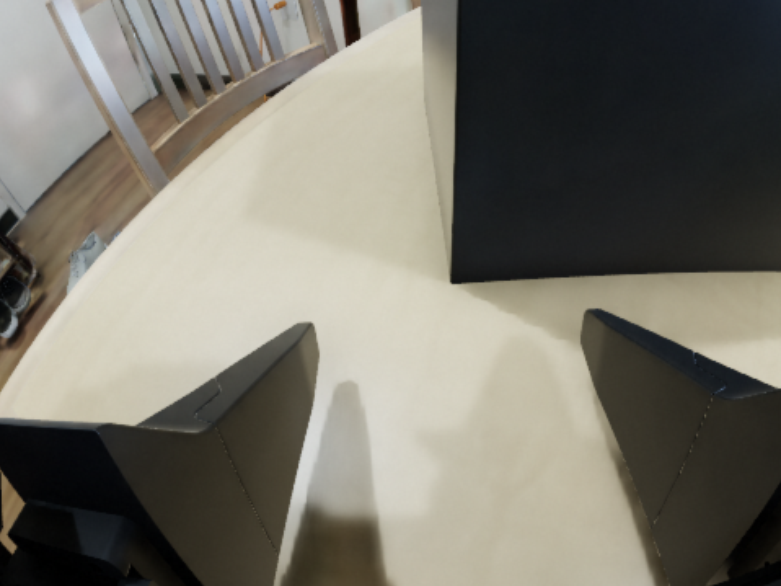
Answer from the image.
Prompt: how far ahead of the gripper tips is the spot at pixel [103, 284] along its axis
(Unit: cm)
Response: About 5cm, forward only.

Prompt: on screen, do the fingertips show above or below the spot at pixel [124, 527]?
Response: In the picture, the fingertips are above the spot at pixel [124, 527].

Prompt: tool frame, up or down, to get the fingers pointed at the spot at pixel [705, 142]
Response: In the gripper's frame, pointing straight at the spot at pixel [705, 142] requires the gripper to move up.

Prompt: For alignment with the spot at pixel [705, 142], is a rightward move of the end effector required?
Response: Yes

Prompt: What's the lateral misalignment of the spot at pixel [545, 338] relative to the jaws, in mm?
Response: Something like 30mm to the right.

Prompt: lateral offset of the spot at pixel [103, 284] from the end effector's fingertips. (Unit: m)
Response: For the spot at pixel [103, 284]: 0.14m to the left.

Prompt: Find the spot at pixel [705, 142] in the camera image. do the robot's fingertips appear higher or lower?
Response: In the camera image, the robot's fingertips appear lower than the spot at pixel [705, 142].

